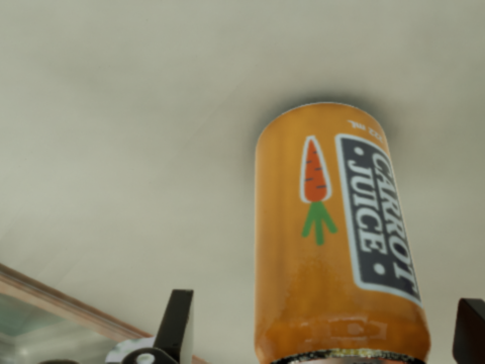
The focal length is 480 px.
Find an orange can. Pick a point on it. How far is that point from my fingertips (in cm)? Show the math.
Where the fingertips would meet: pixel (316, 301), depth ≈ 16.9 cm
Orange can: pixel (307, 208), depth ≈ 15.9 cm
Forward = object depth - fingertip depth = 15.9 - 16.9 = -1.0 cm
Right of the fingertips ≈ -0.5 cm
Down from the fingertips ≈ -3.3 cm
Straight-line distance = √(forward² + right² + down²) = √((-1.0)² + (-0.5)² + (-3.3)²) = 3.5 cm
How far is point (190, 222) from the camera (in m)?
0.27
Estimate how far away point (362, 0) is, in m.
0.16
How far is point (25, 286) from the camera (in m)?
0.33
